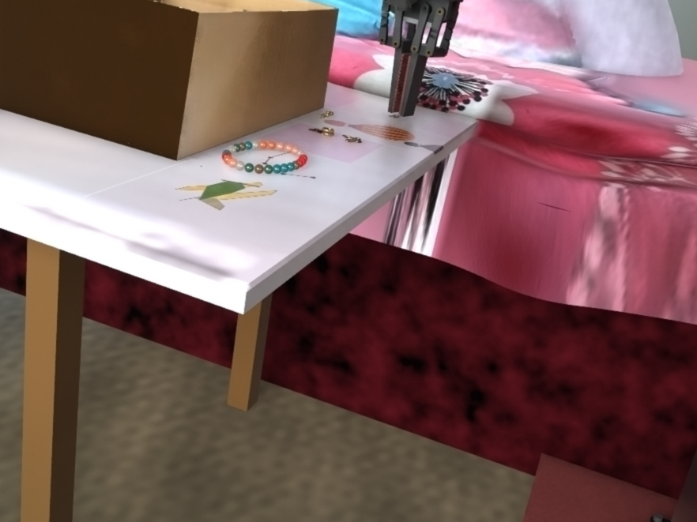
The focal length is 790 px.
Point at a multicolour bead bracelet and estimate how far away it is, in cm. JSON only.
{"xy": [260, 170], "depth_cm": 63.4}
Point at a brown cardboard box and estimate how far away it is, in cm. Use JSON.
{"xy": [114, 76], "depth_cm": 63.0}
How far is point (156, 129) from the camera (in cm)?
63.0
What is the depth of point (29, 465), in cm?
67.2
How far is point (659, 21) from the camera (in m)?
1.50
